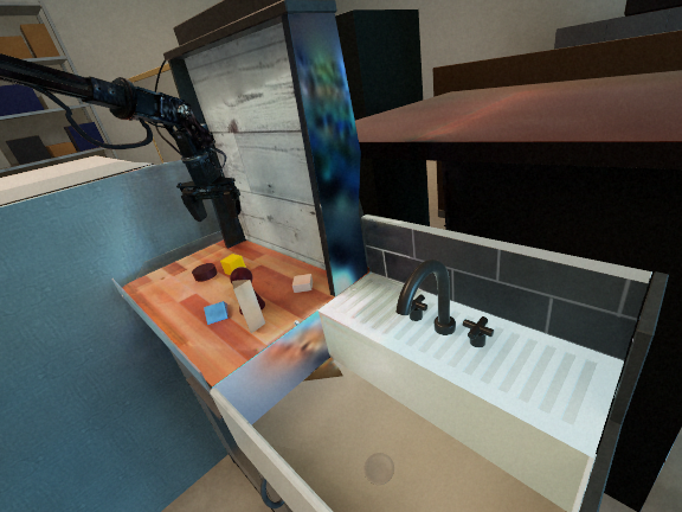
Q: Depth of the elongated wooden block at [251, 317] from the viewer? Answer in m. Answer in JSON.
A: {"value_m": 0.462}
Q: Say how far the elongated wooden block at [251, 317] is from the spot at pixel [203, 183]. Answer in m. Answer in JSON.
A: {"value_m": 0.239}
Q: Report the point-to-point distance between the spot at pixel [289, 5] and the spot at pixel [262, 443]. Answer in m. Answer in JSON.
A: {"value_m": 0.436}
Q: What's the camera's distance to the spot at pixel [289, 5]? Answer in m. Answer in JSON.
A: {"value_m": 0.351}
